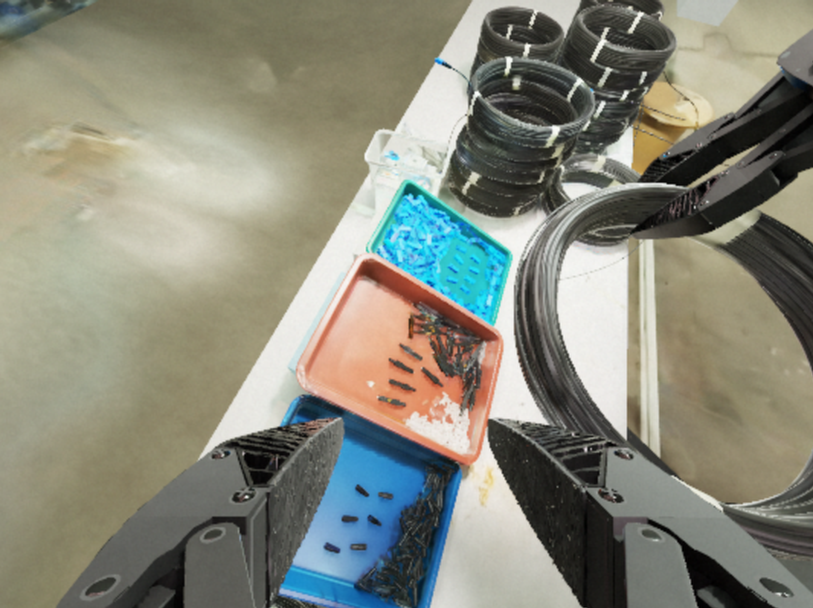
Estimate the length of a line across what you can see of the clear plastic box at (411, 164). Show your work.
Actual size: about 20.6 cm
Opposite edges: (364, 154), (445, 172)
Size in the image = sqrt((445 - 364)^2 + (172 - 154)^2) = 83 px
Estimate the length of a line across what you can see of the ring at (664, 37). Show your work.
Actual size: about 25.1 cm
Opposite edges: (572, 25), (672, 53)
Size in the image = sqrt((672 - 572)^2 + (53 - 25)^2) = 104 px
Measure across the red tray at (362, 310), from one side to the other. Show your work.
Actual size: about 27.1 cm
Opposite edges: (379, 426), (445, 295)
Size in the image = sqrt((445 - 379)^2 + (426 - 295)^2) = 147 px
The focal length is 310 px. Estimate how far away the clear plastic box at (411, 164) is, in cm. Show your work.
Depth = focal length * actual size / size in the image = 310 * 20.6 / 83 = 76.9 cm
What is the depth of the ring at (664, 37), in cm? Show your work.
Depth = focal length * actual size / size in the image = 310 * 25.1 / 104 = 74.8 cm
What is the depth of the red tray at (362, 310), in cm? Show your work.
Depth = focal length * actual size / size in the image = 310 * 27.1 / 147 = 57.1 cm
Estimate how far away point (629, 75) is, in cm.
78.3
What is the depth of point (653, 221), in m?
0.270
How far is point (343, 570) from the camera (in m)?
0.451
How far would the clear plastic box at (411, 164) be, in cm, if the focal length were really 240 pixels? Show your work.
Depth = focal length * actual size / size in the image = 240 * 20.6 / 83 = 59.6 cm
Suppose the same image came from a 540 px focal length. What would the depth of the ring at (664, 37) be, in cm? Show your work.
Depth = focal length * actual size / size in the image = 540 * 25.1 / 104 = 130.3 cm
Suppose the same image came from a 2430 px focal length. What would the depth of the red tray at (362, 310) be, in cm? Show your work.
Depth = focal length * actual size / size in the image = 2430 * 27.1 / 147 = 448.0 cm
